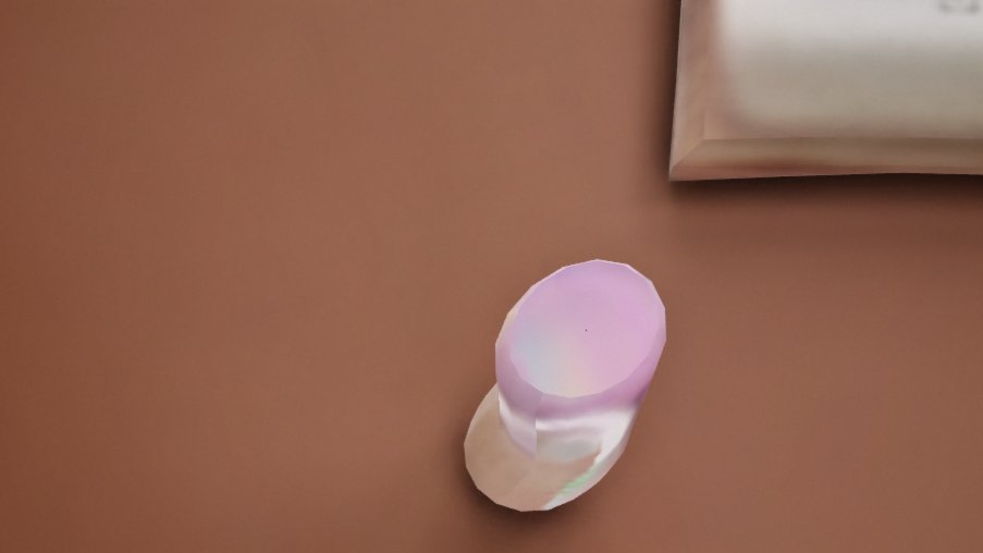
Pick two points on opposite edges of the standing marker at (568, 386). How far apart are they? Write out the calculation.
Real span ≈ 2.1 cm
Endpoints: (495, 358), (637, 413)
Span in pixels = sqrt((637 - 495)^2 + (413 - 358)^2) = 152 px
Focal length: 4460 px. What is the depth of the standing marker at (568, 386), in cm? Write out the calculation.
Depth = focal length * real span / span in pixels = 4460 * 2.1 / 152 = 61.6 cm
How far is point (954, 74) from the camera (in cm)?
64.6
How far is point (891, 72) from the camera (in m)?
0.646
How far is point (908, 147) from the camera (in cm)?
64.5
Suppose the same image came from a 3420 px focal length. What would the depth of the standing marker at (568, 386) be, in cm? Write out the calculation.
Depth = focal length * real span / span in pixels = 3420 * 2.1 / 152 = 47.2 cm
